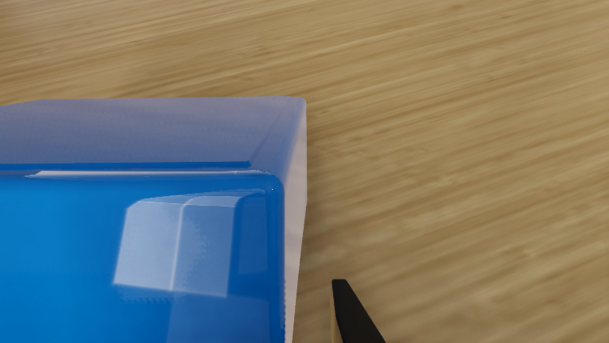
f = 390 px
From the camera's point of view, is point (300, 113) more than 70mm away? yes
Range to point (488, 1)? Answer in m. It's 0.259m away.
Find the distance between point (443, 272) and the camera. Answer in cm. It's 14.8cm away.
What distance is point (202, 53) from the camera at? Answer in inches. 9.1in, roughly.
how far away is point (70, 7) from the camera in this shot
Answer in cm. About 26.3cm.
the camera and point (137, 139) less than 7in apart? yes
